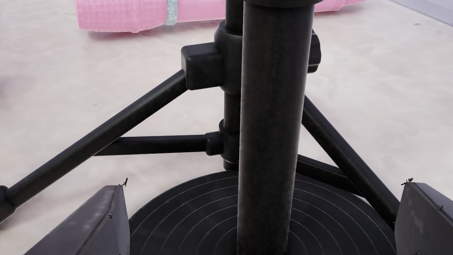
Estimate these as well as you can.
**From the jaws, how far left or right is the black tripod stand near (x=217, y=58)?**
10mm left

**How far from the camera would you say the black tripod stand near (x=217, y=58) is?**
about 171mm

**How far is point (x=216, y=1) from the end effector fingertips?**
about 268mm

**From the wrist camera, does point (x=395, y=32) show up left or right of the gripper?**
right

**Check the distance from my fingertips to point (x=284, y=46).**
about 36mm

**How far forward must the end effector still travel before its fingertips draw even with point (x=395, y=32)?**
about 263mm

